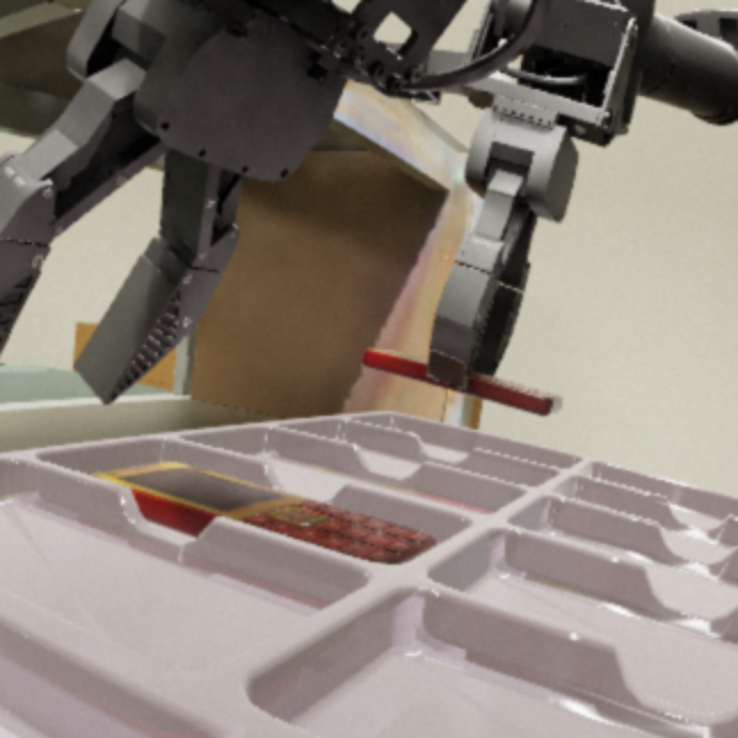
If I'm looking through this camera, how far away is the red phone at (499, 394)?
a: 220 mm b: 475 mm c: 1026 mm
b
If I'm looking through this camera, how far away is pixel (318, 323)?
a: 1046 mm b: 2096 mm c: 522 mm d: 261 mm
a
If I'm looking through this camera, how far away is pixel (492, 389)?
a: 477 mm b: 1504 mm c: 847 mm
a
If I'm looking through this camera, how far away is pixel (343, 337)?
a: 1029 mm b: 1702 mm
a
